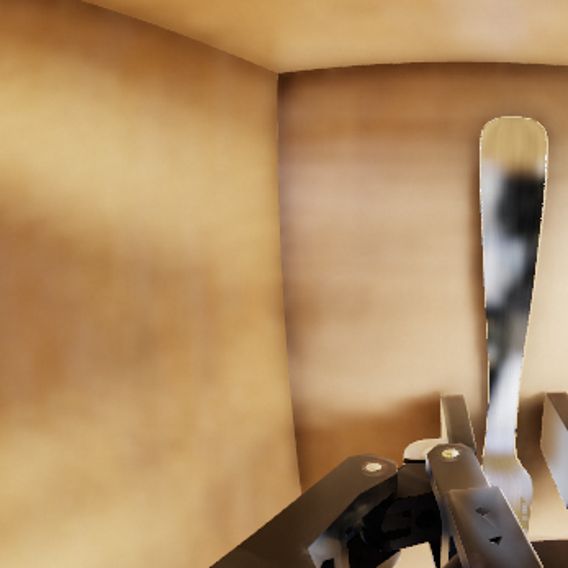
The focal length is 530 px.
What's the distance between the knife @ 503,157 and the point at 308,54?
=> About 6.3 cm
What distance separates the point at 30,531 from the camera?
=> About 7.6 cm
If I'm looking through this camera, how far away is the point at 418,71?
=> About 15.0 cm
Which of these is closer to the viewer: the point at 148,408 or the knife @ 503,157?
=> The point at 148,408
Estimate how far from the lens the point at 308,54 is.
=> About 14.4 cm
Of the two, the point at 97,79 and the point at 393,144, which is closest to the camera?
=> The point at 97,79
